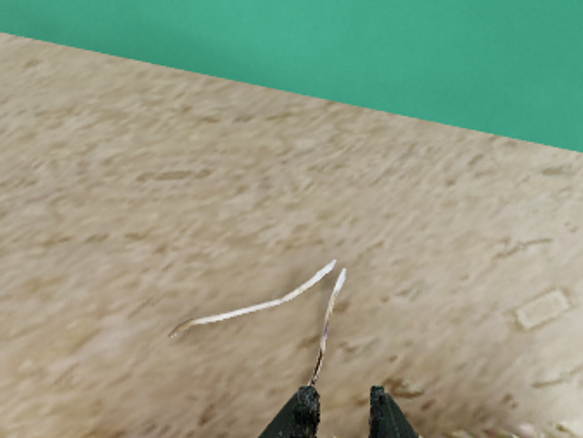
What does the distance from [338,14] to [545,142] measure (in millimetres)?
125

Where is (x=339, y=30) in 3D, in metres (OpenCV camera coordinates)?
(0.026, -0.080, 0.172)

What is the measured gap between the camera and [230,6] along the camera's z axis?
0.184m

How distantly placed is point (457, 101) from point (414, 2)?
0.056m

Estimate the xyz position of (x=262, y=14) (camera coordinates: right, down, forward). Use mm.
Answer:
(-7, -87, 181)

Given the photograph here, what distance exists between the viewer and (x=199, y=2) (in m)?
0.189

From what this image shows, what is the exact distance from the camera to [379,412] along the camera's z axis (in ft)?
0.244

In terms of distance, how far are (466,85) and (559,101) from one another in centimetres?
4.3

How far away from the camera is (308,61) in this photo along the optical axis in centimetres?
19.6

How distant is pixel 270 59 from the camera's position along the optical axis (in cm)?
20.5

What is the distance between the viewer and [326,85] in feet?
0.681

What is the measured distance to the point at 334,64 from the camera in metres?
0.192

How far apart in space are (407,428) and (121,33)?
23.4 cm

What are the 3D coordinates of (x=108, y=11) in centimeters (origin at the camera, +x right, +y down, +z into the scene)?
(-8.1, -9.8, 21.7)

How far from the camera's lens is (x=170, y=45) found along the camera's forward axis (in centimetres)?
22.4

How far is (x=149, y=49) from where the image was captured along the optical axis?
233mm
